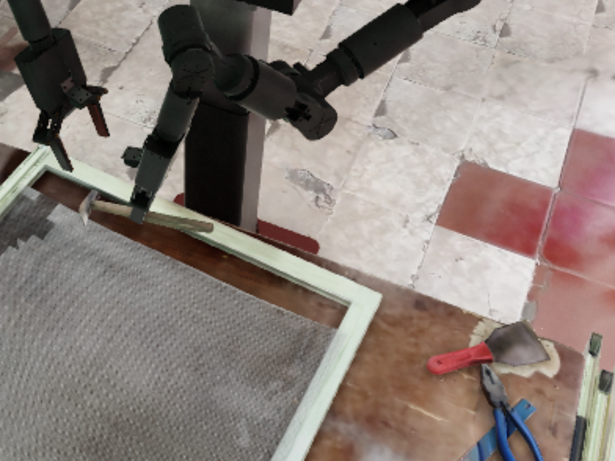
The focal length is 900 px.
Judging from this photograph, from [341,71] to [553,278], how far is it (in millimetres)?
1496

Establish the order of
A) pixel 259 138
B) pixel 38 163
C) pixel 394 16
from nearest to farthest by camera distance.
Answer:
pixel 394 16, pixel 38 163, pixel 259 138

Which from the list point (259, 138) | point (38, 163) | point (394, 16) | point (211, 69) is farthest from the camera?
point (259, 138)

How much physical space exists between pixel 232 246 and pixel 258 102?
410 millimetres

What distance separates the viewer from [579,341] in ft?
8.631

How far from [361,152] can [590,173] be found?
0.739 meters

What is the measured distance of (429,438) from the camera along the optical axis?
1.482 meters

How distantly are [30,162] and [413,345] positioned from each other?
799mm

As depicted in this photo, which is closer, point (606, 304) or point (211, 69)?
point (211, 69)

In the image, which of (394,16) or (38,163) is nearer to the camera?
(394,16)

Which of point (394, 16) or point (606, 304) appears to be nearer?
point (394, 16)

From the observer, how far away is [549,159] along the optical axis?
3.064 metres

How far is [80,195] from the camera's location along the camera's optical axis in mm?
1702

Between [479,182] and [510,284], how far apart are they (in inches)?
15.40

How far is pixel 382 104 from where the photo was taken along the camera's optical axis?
3.147 meters

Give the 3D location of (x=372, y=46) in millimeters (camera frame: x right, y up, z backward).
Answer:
(106, 301, -1470)

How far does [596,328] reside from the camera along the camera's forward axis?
8.736 feet

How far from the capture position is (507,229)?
285.8cm

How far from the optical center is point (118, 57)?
3.166 metres

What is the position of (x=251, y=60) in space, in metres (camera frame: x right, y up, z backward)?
(-0.080, 0.247, -1.292)

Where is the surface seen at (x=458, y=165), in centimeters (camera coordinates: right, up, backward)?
(48.8, 21.6, -300.3)

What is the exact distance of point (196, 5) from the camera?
1774mm

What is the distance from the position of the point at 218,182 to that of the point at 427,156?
1.056 meters
